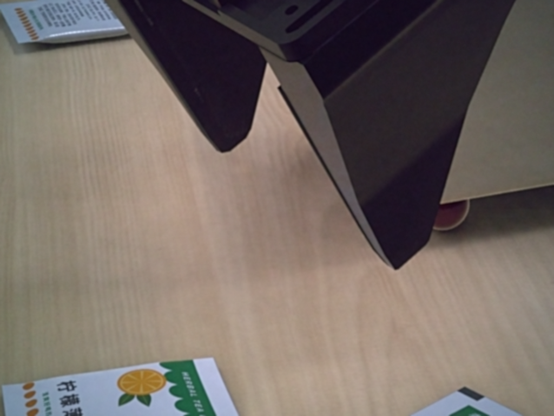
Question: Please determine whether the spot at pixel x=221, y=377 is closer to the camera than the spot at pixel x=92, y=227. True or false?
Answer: true

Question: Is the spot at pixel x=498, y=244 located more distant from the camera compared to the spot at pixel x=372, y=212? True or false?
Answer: true

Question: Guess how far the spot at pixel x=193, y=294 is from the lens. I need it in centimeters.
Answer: 77.1

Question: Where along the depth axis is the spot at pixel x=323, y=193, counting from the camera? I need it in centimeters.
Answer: 85.5

